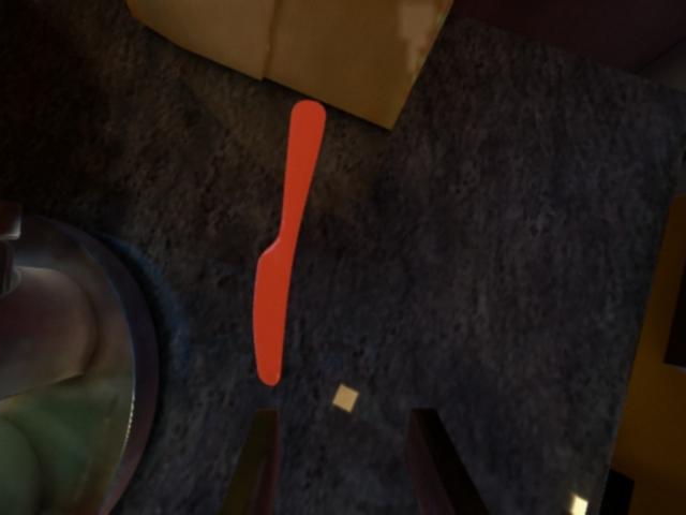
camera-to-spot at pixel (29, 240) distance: 10.8 cm
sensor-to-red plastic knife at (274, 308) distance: 13.5 cm
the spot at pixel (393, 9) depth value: 9.4 cm
